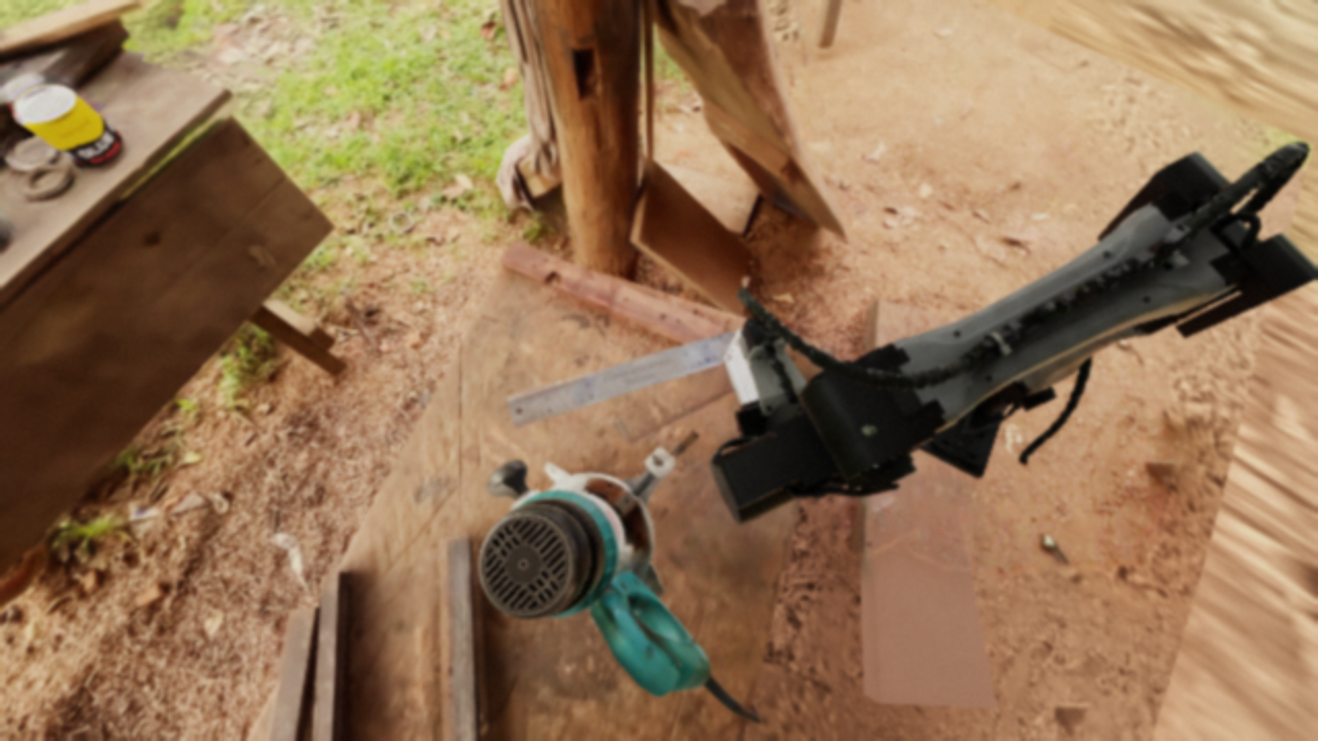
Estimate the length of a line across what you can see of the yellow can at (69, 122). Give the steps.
True size ≈ 8.7 cm
Opposite edges: (53, 146), (84, 101)
Size in pixels = √((84 − 53)² + (146 − 101)²) = 55 px
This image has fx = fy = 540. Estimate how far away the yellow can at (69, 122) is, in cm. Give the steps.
Depth = focal length × true size / size in pixels = 540 × 8.7 / 55 = 85.4 cm
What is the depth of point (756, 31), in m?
0.969
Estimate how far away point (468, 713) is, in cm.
57.6
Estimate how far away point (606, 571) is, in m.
0.507
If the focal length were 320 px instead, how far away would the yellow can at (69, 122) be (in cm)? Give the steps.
Depth = focal length × true size / size in pixels = 320 × 8.7 / 55 = 50.6 cm
